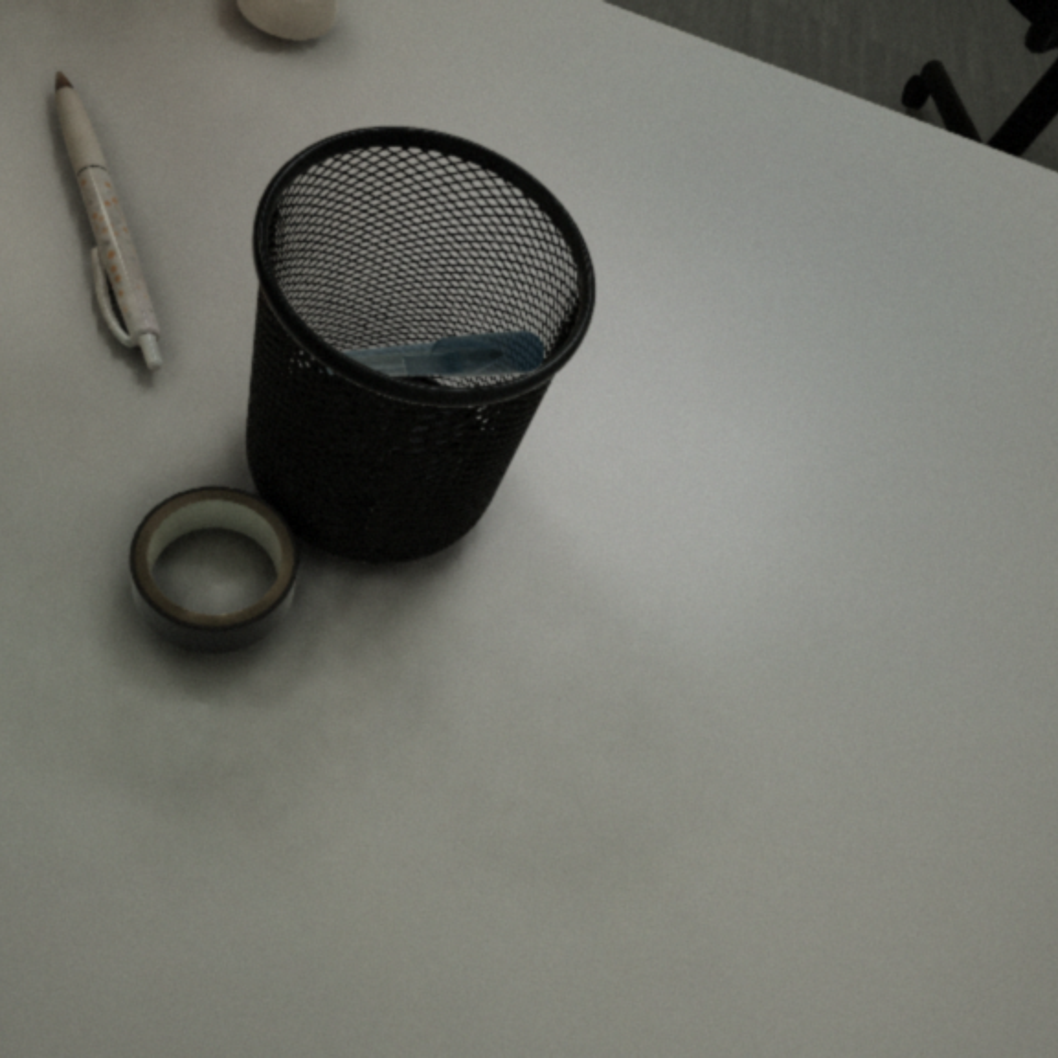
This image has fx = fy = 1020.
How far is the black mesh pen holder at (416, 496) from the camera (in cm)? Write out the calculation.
Actual size ~ 12.6 cm
Edges: (414, 559), (427, 128)
Apparent size = sqrt((427 - 414)**2 + (559 - 128)**2) = 431 px
Distance = focal length * actual size / apparent size = 1020 * 12.6 / 431 = 29.8 cm
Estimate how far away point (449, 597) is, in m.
0.333
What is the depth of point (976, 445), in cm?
43.6
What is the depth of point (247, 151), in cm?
40.2
